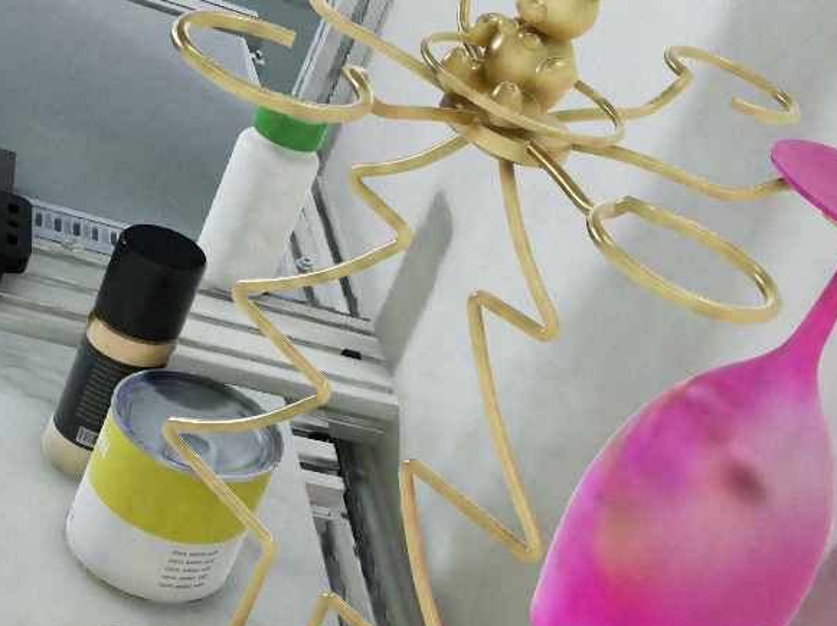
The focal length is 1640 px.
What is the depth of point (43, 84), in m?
1.088
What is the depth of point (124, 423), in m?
0.663
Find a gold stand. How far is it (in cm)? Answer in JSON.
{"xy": [539, 56], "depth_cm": 45.3}
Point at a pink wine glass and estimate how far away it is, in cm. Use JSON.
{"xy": [716, 534], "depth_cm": 46.9}
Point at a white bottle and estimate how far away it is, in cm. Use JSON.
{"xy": [262, 213], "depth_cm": 91.8}
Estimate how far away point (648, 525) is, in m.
0.475
